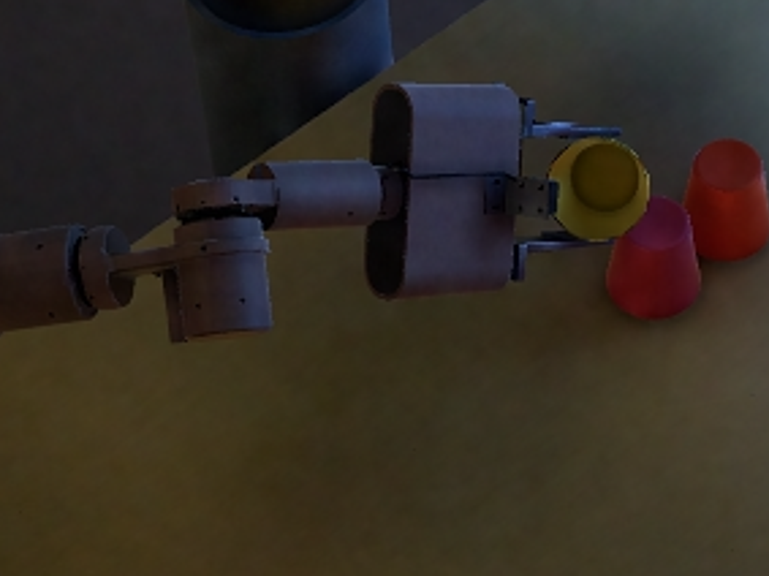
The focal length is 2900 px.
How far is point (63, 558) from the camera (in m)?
2.207
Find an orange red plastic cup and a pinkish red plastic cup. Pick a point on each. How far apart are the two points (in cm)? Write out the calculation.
Orange red plastic cup: pixel (735, 202), depth ≈ 229.6 cm
Pinkish red plastic cup: pixel (645, 275), depth ≈ 227.8 cm
Offset across the image ≈ 9.2 cm
Depth offset = 229.6 - 227.8 = 1.8 cm
Straight-line distance = √(offset across the image² + depth offset²) = √(9.2² + 1.8²) = 9.4 cm
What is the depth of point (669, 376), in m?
2.278
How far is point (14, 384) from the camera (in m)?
2.309
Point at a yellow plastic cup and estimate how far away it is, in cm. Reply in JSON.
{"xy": [599, 183], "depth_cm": 218.6}
